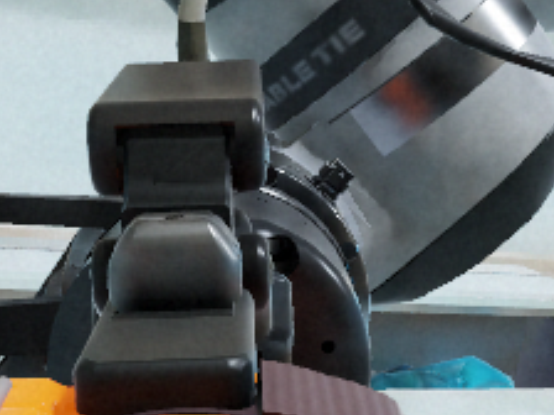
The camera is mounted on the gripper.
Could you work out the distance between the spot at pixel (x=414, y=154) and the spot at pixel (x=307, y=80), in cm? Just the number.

4

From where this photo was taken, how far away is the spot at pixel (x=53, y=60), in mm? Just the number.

1200

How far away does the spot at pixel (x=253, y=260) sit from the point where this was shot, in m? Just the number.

0.17

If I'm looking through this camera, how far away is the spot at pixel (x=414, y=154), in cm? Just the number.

37

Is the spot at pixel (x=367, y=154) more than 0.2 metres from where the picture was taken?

yes

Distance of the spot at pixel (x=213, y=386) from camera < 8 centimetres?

no

